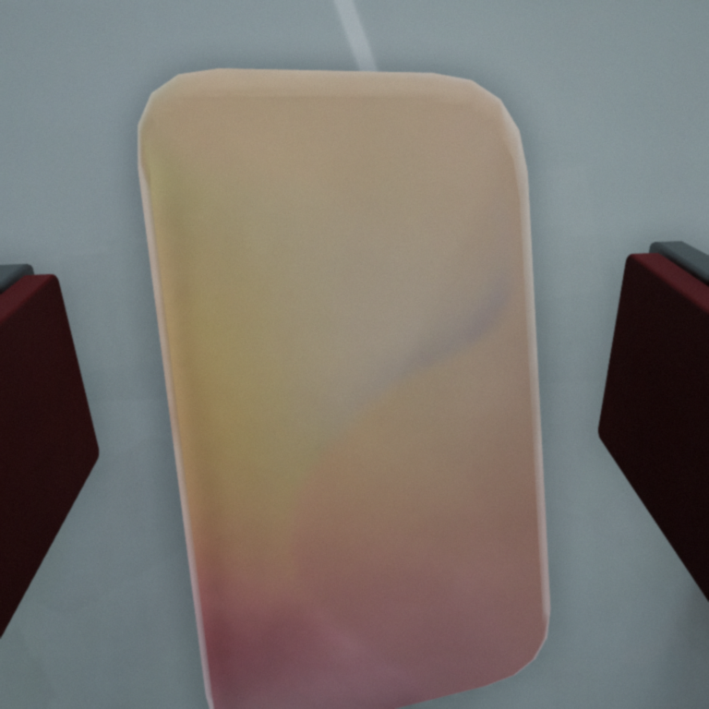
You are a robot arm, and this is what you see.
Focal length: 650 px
> At what distance from the camera does the eraser at [356, 219] appear? Tell me briefly.
Depth: 64 millimeters.
> Depth of point [212, 347] from the viewer? Tell me briefly.
It's 67 millimeters away.
> Checking: how far is the eraser at [356, 219] from point [516, 345]? Tell me briefly.
My estimate is 21 millimeters.
> Need depth of point [437, 535] from the camera. Tell me briefly.
About 75 millimeters.
